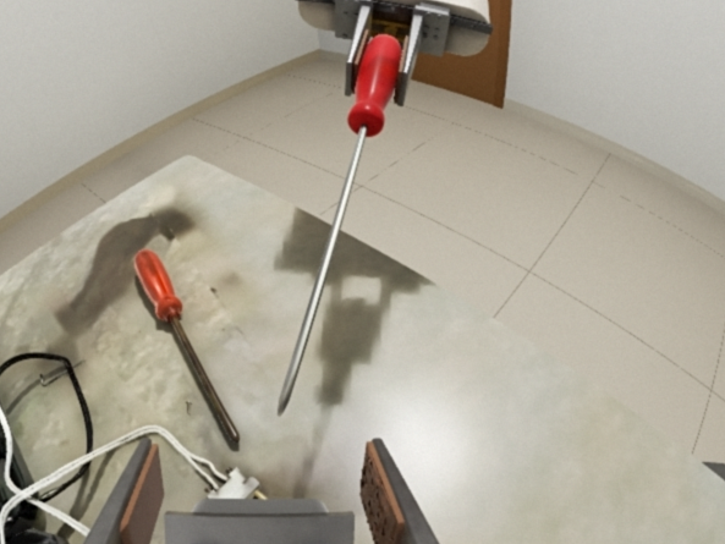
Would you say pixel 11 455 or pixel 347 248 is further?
pixel 347 248

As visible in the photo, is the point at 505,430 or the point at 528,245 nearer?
the point at 505,430

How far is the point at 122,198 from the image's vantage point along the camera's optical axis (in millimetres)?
528

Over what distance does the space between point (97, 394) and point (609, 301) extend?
1633 mm

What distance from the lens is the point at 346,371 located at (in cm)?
34.8

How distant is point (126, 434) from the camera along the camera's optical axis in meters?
0.295

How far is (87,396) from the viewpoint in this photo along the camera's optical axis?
0.323 meters

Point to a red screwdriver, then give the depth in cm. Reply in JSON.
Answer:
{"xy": [366, 108], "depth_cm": 24.4}

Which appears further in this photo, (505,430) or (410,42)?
(505,430)

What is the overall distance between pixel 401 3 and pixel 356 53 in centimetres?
8.5

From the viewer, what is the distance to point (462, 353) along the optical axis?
0.359 m

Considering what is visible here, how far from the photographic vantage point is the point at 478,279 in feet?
5.202

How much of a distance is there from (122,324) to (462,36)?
0.384m

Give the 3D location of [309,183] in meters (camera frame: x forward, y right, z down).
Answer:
(2.007, -0.225, -0.390)

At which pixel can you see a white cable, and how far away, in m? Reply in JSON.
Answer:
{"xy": [11, 505], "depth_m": 0.196}

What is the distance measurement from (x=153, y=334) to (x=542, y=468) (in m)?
0.335

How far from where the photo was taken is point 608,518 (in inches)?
10.21

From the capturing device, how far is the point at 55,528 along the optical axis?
240 millimetres

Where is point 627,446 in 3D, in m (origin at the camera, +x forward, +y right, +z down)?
(0.297, 0.209, 0.123)
